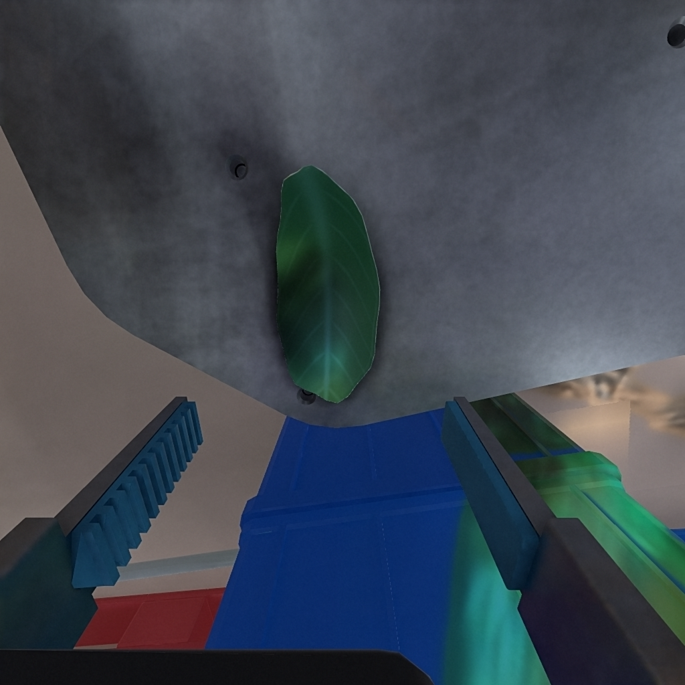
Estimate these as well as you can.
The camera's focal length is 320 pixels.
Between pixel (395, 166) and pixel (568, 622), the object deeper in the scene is pixel (395, 166).
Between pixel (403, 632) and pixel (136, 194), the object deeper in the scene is pixel (403, 632).
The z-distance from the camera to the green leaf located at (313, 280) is 17.9 cm.
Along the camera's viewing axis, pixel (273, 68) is 16.0 cm out.
